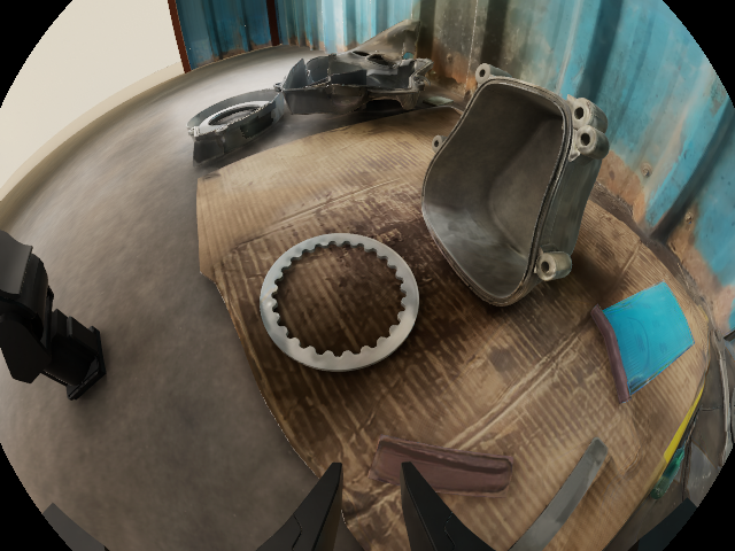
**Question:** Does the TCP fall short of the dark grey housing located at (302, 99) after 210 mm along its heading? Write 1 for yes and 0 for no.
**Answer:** 1

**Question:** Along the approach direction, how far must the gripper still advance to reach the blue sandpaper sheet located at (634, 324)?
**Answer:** Around 90 mm.

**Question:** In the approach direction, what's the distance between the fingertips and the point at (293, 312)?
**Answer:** Around 121 mm.

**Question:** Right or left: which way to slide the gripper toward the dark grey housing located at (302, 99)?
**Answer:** Left.

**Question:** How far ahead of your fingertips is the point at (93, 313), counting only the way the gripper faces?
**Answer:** Around 123 mm.

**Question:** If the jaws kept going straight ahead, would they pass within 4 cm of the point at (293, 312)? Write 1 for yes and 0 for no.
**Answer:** 0

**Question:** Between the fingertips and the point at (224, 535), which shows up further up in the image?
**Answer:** The fingertips.

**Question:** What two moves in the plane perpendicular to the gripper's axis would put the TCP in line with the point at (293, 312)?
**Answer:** Left by 60 mm; up by 33 mm.

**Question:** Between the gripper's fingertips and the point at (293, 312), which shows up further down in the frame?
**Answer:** The gripper's fingertips.

